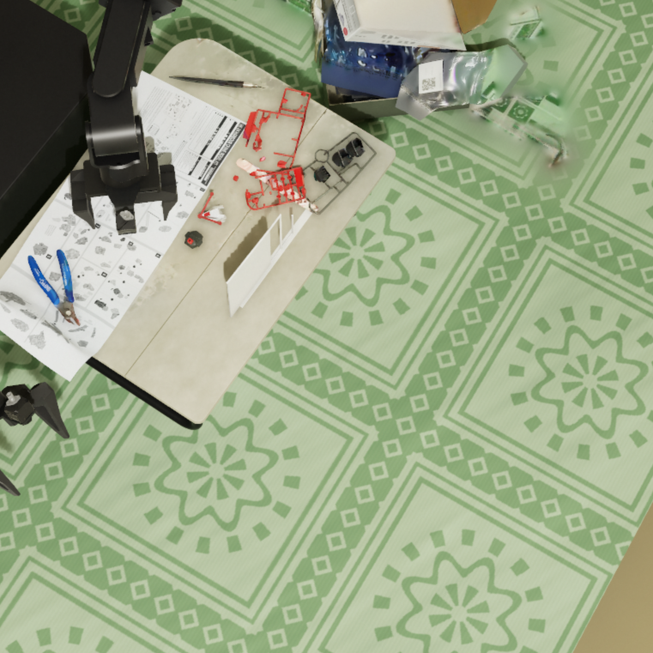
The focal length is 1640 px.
| lens-to-plastic bag at (x=431, y=75) distance | 2.64 meters |
| camera-to-point at (x=347, y=378) distance | 2.54 meters |
| range to the model kit box at (x=397, y=3) | 2.59 meters |
| the dark grey parts runner at (x=344, y=155) z-depth | 2.41 meters |
